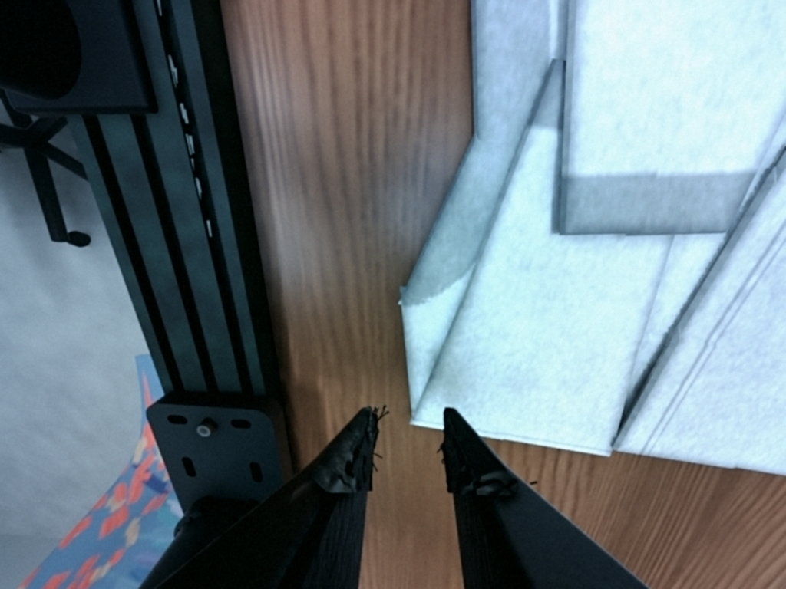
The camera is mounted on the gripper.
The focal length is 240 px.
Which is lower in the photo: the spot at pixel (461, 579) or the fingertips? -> The spot at pixel (461, 579)
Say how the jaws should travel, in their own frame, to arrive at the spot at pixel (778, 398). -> 7.5 in right, 0.7 in down, 1.8 in forward
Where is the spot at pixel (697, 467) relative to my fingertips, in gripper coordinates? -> 7.3 in right, 3.1 in down, 2.2 in forward
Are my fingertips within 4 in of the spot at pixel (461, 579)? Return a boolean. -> False
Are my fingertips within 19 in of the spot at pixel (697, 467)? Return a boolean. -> True
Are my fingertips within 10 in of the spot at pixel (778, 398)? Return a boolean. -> True
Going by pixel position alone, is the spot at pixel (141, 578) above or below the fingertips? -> Below
